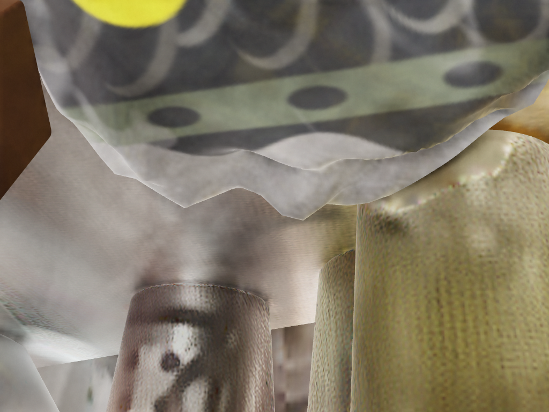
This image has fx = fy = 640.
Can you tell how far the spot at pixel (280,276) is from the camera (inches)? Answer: approx. 11.0 inches
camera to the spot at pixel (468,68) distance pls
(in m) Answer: approx. 0.102 meters
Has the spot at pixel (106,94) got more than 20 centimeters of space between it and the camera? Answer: no
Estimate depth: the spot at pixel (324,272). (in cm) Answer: approx. 25.5 centimeters
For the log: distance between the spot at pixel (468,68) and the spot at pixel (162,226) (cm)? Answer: approx. 15.2 centimeters
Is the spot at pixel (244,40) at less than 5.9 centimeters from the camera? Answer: no
